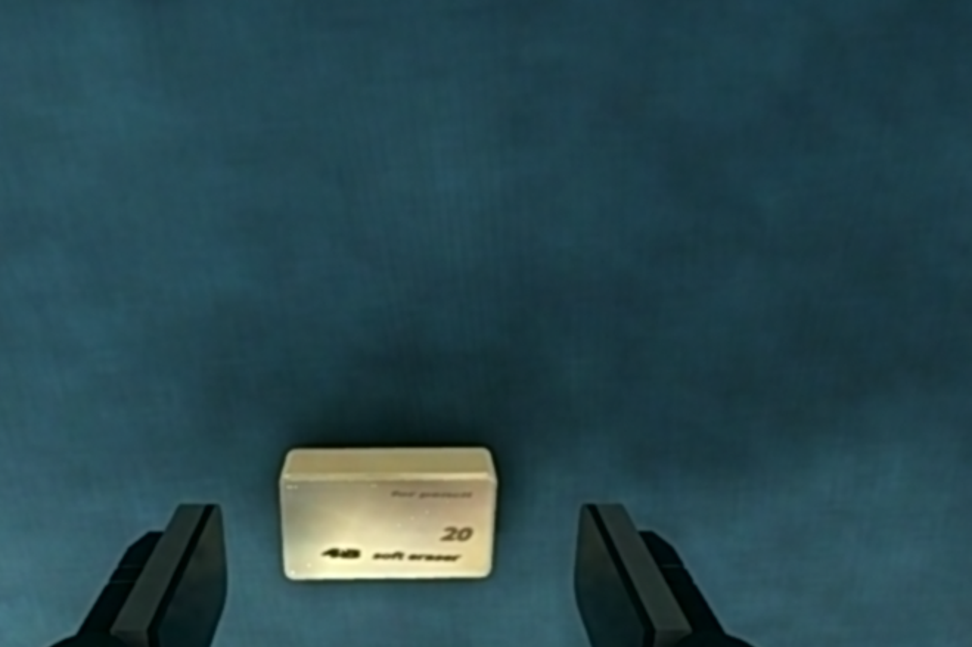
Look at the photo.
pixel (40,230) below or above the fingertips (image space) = above
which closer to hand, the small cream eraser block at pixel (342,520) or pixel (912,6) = small cream eraser block at pixel (342,520)
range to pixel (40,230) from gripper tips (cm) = 9.3
